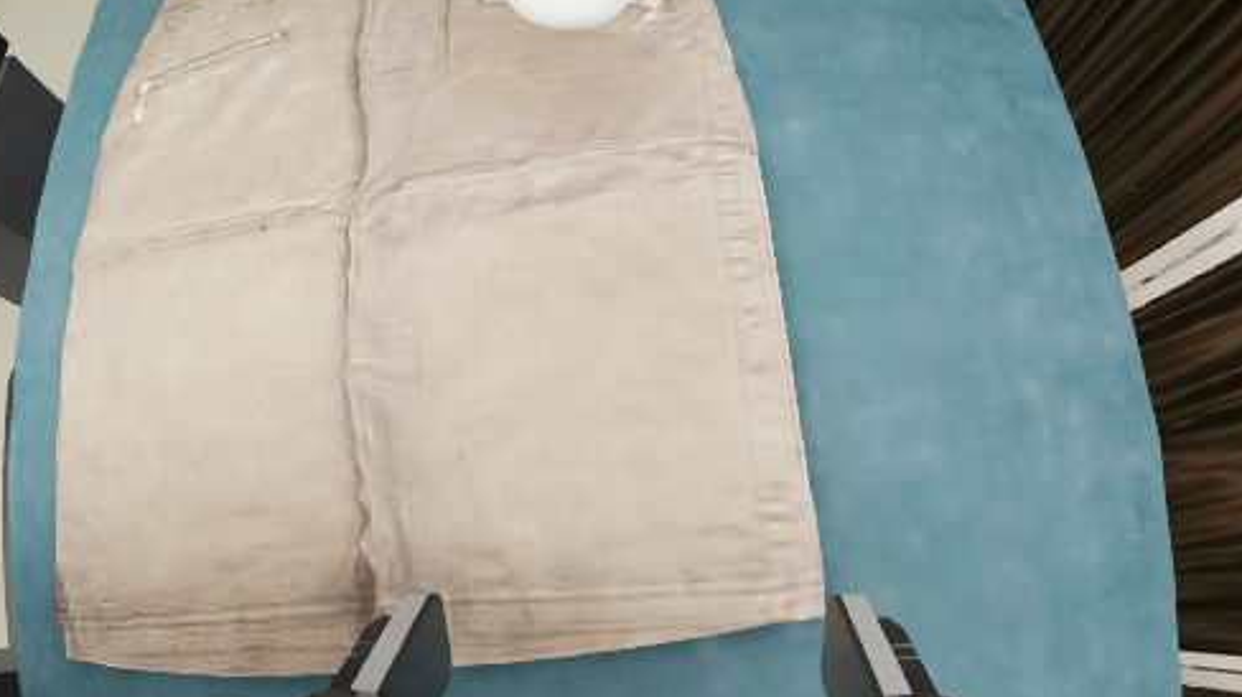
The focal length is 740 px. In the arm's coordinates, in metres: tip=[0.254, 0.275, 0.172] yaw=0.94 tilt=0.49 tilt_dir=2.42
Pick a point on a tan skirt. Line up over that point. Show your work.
Tan skirt: pixel (273, 242)
Spot straight below the gripper: (626, 592)
Gap right in the picture ≈ -0.199 m
Gap up in the picture ≈ 0.182 m
Picture right, in the arm's axes = (cos(yaw), sin(yaw)) = (cos(0.94), sin(0.94)) = (0.590, 0.808)
Picture up, in the arm's axes = (-sin(yaw), cos(yaw)) = (-0.808, 0.590)
Move = gap right × picture right + gap up × picture up = -0.199 × (0.590, 0.808) + 0.182 × (-0.808, 0.590) = (-0.264, -0.053) m
New position = tip + move = (0.254, 0.275) + (-0.264, -0.053) = (-0.010, 0.222) m
Distance to move = √((-0.264)² + (-0.053)²) = 0.269 m
Already lined up (within 0.02 m)? 0.269 ≥ 0.02, so no
